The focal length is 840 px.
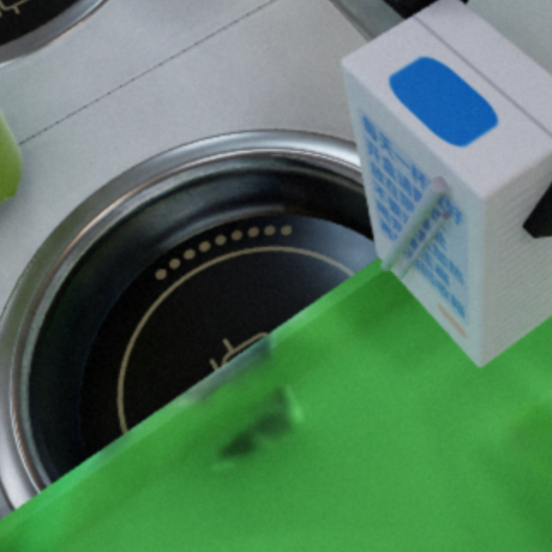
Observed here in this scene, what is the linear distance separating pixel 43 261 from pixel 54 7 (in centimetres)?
23.7

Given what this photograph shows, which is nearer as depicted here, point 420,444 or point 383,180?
point 383,180

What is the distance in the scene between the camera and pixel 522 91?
8.40 inches

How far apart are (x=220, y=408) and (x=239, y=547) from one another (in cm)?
5.8

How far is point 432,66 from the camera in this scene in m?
0.224

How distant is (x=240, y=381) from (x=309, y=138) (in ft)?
0.455

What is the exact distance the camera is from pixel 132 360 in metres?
0.443

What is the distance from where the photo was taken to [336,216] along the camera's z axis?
45.1cm

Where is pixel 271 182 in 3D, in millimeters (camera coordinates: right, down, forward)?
(-1, -49, 445)

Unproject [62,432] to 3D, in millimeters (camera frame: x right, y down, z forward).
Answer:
(-102, 76, 419)

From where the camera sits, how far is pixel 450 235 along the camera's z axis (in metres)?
0.235

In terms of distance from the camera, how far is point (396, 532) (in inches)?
12.80

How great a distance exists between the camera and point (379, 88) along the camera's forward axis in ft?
0.733

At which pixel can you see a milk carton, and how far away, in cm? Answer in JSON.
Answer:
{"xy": [446, 102], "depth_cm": 21.7}

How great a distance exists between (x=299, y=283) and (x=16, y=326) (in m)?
0.139

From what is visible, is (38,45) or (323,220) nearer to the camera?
(323,220)

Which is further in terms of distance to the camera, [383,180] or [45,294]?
[45,294]

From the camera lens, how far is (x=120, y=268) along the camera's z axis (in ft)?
1.512
